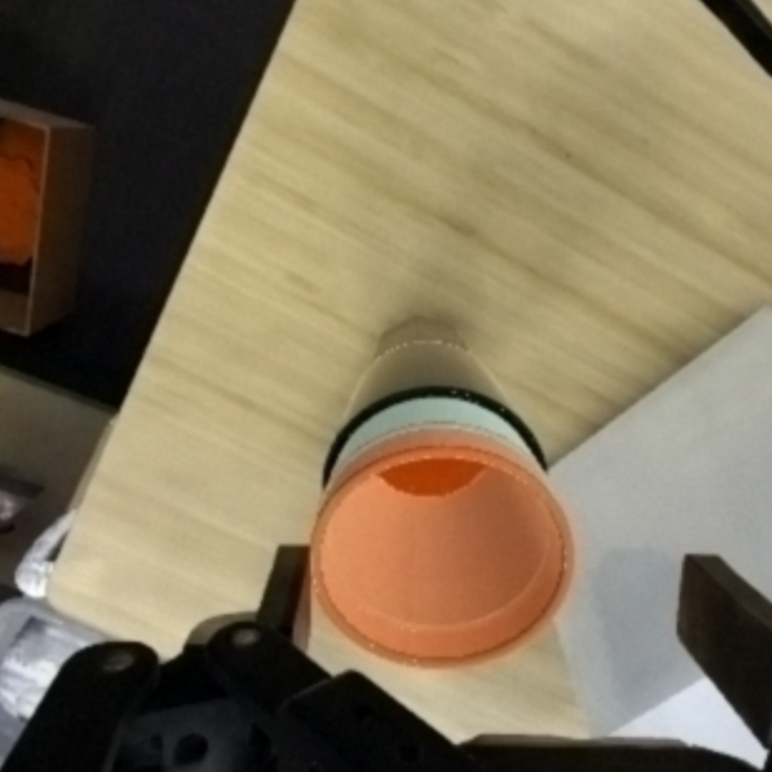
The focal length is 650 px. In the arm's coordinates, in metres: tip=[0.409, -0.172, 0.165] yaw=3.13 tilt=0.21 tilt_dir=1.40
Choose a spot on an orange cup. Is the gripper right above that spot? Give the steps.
Orange cup: pixel (449, 525)
Going straight down, the gripper lands at: (454, 408)
Error right in the image ≈ -0.001 m
Error up in the image ≈ -0.041 m
Image right, in the arm's axes = (cos(yaw), sin(yaw)) = (cos(3.13), sin(3.13)) = (-1.000, 0.012)
Image up, in the arm's axes = (-sin(yaw), cos(yaw)) = (-0.012, -1.000)
Move = error right × image right + error up × image up = -0.001 × (-1.000, 0.012) + (-0.041) × (-0.012, -1.000) = (0.001, 0.041) m
Target = tip + move = (0.409, -0.172) + (0.001, 0.041) = (0.410, -0.131) m
Distance to move = √(0.001² + 0.041²) = 0.041 m
Lined up (within 0.02 m)? 0.041 ≥ 0.02, so no
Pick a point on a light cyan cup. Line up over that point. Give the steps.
Light cyan cup: pixel (359, 442)
Going straight down, the gripper lands at: (454, 408)
Error right in the image ≈ -0.034 m
Error up in the image ≈ 0.014 m (as if seen from straight overhead; perspective puts the point's pixel below the landing spot)
Image right, in the arm's axes = (cos(yaw), sin(yaw)) = (cos(3.13), sin(3.13)) = (-1.000, 0.012)
Image up, in the arm's axes = (-sin(yaw), cos(yaw)) = (-0.012, -1.000)
Move = error right × image right + error up × image up = -0.034 × (-1.000, 0.012) + 0.014 × (-0.012, -1.000) = (0.034, -0.014) m
Target = tip + move = (0.409, -0.172) + (0.034, -0.014) = (0.443, -0.186) m
Distance to move = √(0.034² + (-0.014)²) = 0.037 m
Lined up to begin with (within 0.02 m)? 0.037 ≥ 0.02, so no
